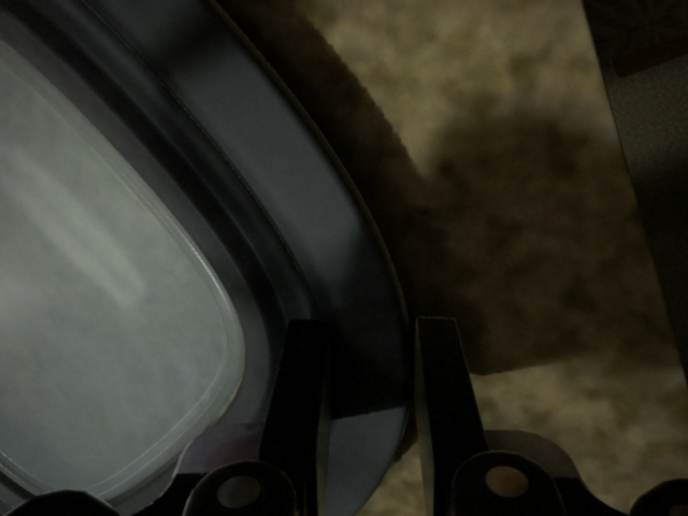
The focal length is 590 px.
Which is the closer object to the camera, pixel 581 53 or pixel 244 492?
pixel 244 492

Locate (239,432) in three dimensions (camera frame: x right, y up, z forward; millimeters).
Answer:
(-15, -25, 83)

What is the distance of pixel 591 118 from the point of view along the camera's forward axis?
9.6 cm

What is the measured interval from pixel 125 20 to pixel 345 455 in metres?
0.089

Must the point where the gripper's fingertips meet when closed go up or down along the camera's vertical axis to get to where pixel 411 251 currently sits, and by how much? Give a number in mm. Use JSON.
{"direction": "up", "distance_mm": 23}

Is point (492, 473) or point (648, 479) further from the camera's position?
point (648, 479)

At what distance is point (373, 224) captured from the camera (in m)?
0.101

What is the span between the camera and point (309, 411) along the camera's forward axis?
0.272ft

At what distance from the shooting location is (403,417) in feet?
0.363

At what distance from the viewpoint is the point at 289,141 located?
3.84 inches

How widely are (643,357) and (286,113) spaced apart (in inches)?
3.15

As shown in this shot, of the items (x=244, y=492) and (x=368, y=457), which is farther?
(x=368, y=457)

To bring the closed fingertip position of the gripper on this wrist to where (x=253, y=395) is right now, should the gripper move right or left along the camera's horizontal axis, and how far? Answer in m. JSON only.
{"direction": "left", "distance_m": 0.024}

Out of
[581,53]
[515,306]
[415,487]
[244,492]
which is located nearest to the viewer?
[244,492]

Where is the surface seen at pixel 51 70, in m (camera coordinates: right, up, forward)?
(-0.054, 0.035, 0.111)

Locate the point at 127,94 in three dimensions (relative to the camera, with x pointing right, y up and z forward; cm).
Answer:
(-4.0, 3.0, 11.1)

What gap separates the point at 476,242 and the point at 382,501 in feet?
0.238

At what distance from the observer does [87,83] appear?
11.0 cm

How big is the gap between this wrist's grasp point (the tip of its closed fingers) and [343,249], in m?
0.025

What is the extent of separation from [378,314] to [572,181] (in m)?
0.041

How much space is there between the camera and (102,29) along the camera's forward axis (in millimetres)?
107

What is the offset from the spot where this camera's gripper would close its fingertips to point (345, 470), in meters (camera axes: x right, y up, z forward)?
(-0.005, -0.022, 0.008)

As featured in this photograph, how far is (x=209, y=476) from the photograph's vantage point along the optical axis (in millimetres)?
67

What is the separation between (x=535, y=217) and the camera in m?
0.105

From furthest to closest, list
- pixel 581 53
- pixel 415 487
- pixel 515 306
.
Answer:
pixel 415 487, pixel 515 306, pixel 581 53

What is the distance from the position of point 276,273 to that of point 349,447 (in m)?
0.037

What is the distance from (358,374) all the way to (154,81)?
6.5cm
